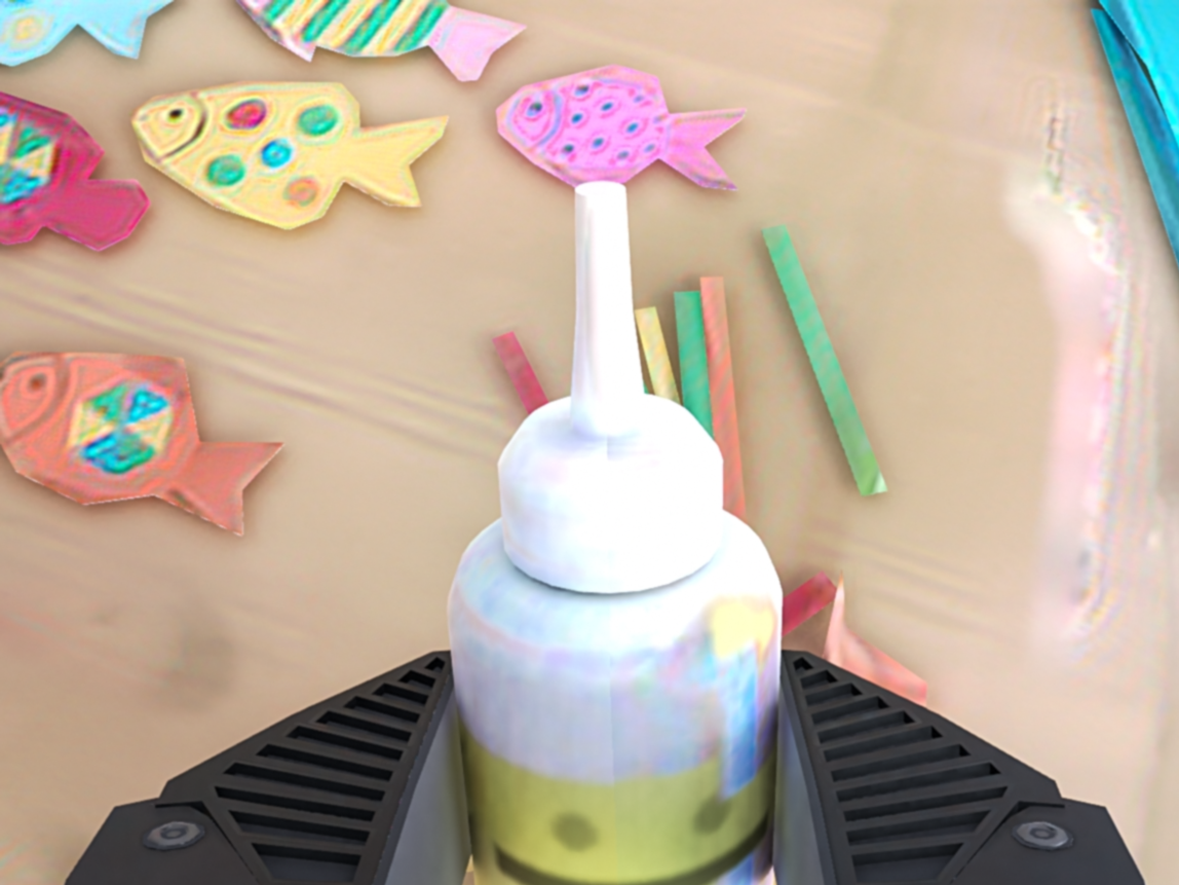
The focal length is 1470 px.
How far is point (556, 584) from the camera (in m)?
0.158
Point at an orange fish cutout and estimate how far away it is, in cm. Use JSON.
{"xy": [46, 433], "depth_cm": 29.7}
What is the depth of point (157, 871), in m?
0.133
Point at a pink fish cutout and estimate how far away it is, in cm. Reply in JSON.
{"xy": [613, 102], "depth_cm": 34.1}
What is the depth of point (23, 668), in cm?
27.8
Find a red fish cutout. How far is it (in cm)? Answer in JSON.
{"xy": [30, 178], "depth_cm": 32.7}
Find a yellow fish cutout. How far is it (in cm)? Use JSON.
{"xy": [245, 135], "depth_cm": 33.4}
